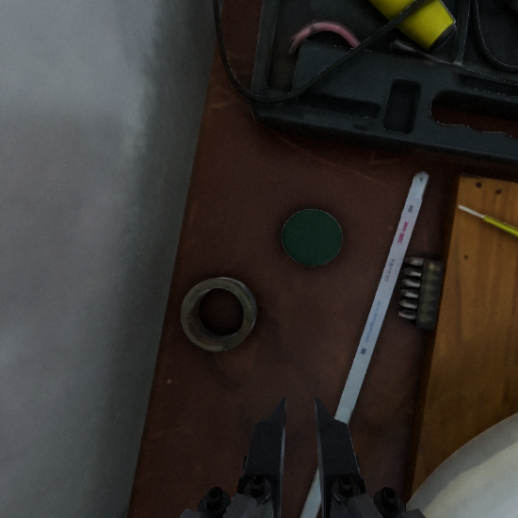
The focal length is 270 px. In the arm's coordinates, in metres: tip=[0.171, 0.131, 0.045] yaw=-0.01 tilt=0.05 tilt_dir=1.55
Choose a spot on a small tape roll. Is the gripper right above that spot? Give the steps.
Small tape roll: pixel (189, 318)
Spot straight below the gripper: (300, 373)
Error right in the image ≈ -0.074 m
Error up in the image ≈ 0.042 m
Image right, in the arm's axes = (cos(yaw), sin(yaw)) = (cos(-0.01), sin(-0.01)) = (1.000, -0.010)
Image up, in the arm's axes = (-sin(yaw), cos(yaw)) = (0.010, 1.000)
Move = error right × image right + error up × image up = -0.074 × (1.000, -0.010) + 0.042 × (0.010, 1.000) = (-0.074, 0.043) m
Goal = tip + move = (0.171, 0.131) + (-0.074, 0.043) = (0.097, 0.174) m
Length of the move = √((-0.074)² + 0.043²) = 0.086 m
Lined up (within 0.02 m)? 0.086 ≥ 0.02, so no
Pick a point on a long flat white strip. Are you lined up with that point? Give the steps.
Long flat white strip: pixel (407, 228)
Spot straight below the gripper: (300, 373)
Error right in the image ≈ 0.078 m
Error up in the image ≈ 0.105 m
Image right, in the arm's axes = (cos(yaw), sin(yaw)) = (cos(-0.01), sin(-0.01)) = (1.000, -0.010)
Image up, in the arm's axes = (-sin(yaw), cos(yaw)) = (0.010, 1.000)
Move = error right × image right + error up × image up = 0.078 × (1.000, -0.010) + 0.105 × (0.010, 1.000) = (0.079, 0.104) m
Goal = tip + move = (0.171, 0.131) + (0.079, 0.104) = (0.250, 0.235) m
Length of the move = √(0.079² + 0.104²) = 0.131 m
Lined up (within 0.02 m)? 0.131 ≥ 0.02, so no
